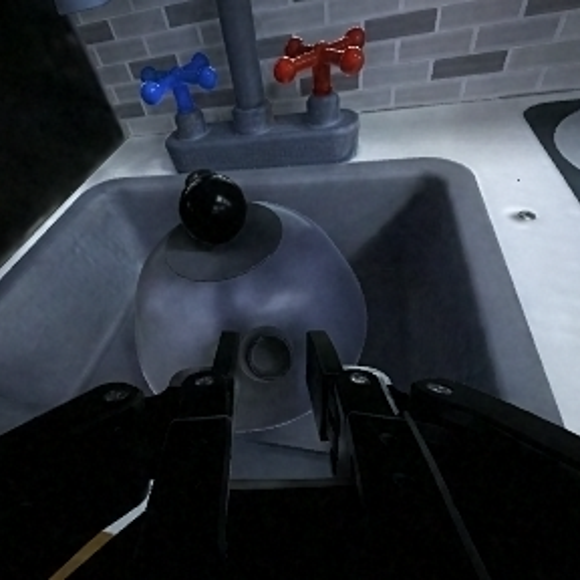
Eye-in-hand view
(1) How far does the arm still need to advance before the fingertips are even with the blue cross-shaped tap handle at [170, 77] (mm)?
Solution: approximately 106 millimeters
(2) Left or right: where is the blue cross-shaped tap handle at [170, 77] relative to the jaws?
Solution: left
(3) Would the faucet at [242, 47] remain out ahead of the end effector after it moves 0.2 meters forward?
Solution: nope
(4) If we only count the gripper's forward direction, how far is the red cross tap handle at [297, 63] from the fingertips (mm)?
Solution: approximately 79 millimeters
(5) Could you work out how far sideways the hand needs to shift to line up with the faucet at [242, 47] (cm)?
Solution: left: 1.3 centimeters
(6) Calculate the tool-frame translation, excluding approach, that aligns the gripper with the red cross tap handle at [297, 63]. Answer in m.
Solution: right: 0.016 meters, up: 0.131 meters
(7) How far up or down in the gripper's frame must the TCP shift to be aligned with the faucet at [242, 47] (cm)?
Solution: up: 14.2 centimeters
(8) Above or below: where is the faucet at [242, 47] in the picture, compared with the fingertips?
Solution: above
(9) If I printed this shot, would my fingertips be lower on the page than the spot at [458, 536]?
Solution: nope
